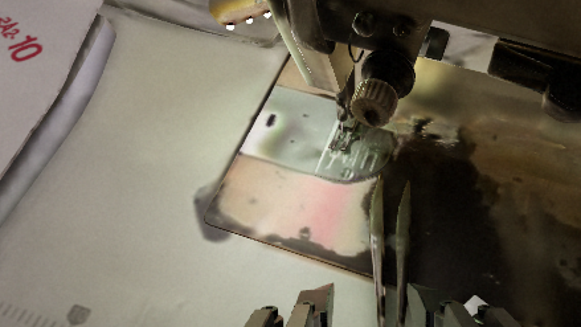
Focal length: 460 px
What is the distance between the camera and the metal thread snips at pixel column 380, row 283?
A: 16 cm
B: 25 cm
B
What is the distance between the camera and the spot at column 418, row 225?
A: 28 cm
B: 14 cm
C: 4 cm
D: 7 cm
A
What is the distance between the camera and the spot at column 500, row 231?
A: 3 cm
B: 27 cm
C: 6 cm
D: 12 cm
B
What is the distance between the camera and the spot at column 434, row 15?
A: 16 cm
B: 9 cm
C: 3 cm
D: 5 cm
A
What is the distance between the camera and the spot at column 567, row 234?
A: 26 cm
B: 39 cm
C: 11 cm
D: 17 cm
A
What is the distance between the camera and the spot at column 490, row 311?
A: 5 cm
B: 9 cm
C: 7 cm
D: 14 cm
D
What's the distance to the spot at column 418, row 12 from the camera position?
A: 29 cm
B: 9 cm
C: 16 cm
C
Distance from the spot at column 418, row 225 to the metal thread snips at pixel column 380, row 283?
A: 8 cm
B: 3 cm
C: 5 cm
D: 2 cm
C
